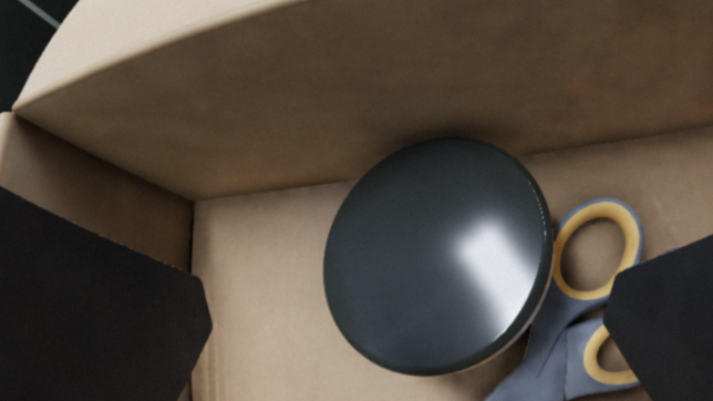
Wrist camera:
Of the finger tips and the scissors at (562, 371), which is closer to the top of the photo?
The finger tips
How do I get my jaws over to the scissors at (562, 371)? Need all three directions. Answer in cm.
6.4 to the right, 7.7 down, 5.2 forward
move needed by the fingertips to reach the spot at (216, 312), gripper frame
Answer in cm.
9.5 to the left, 10.0 down, 11.7 forward
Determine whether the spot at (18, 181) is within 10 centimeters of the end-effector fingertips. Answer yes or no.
No
